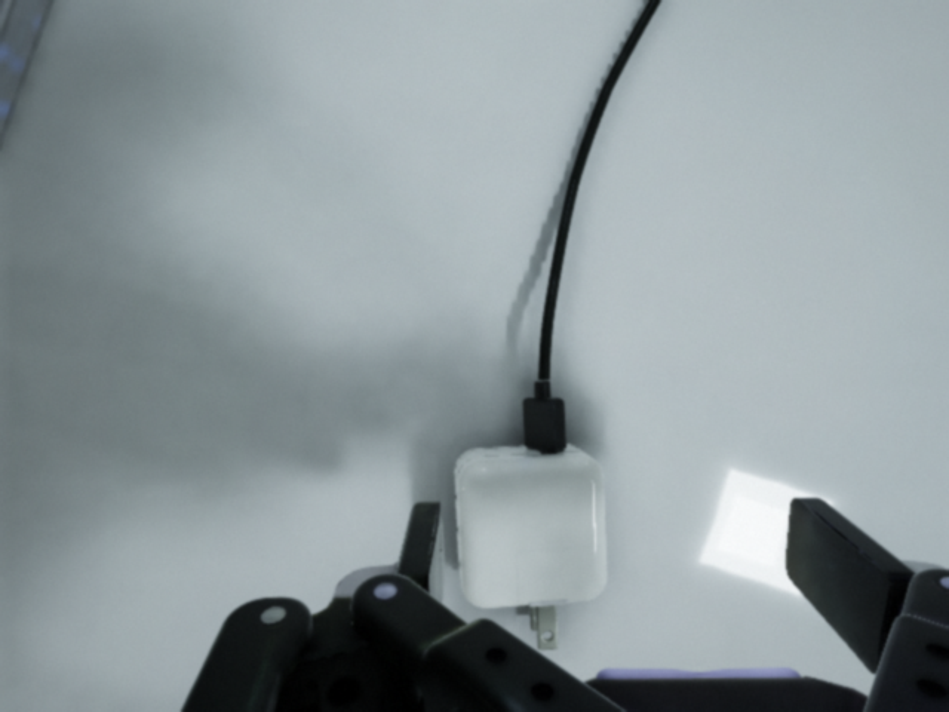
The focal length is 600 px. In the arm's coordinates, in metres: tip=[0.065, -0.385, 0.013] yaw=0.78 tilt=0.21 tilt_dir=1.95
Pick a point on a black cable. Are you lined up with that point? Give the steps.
Black cable: pixel (546, 343)
Going straight down, the gripper lands at: (589, 497)
Error right in the image ≈ -0.010 m
Error up in the image ≈ 0.047 m
Image right, in the arm's axes = (cos(yaw), sin(yaw)) = (cos(0.78), sin(0.78)) = (0.711, 0.703)
Image up, in the arm's axes = (-sin(yaw), cos(yaw)) = (-0.703, 0.711)
Move = error right · image right + error up · image up = -0.010 · (0.711, 0.703) + 0.047 · (-0.703, 0.711) = (-0.040, 0.026) m
New position = tip + move = (0.065, -0.385) + (-0.040, 0.026) = (0.025, -0.359) m
Length of the move = √((-0.040)² + 0.026²) = 0.048 m
Lined up (within 0.02 m)? 0.048 ≥ 0.02, so no
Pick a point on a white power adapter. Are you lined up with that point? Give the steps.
White power adapter: pixel (541, 561)
Going straight down, the gripper lands at: (589, 497)
Error right in the image ≈ -0.014 m
Error up in the image ≈ -0.018 m
Image right, in the arm's axes = (cos(yaw), sin(yaw)) = (cos(0.78), sin(0.78)) = (0.711, 0.703)
Image up, in the arm's axes = (-sin(yaw), cos(yaw)) = (-0.703, 0.711)
Move = error right · image right + error up · image up = -0.014 · (0.711, 0.703) + (-0.018) · (-0.703, 0.711) = (0.003, -0.023) m
New position = tip + move = (0.065, -0.385) + (0.003, -0.023) = (0.068, -0.408) m
Length of the move = √(0.003² + (-0.023)²) = 0.023 m
Lined up (within 0.02 m)? 0.023 ≥ 0.02, so no
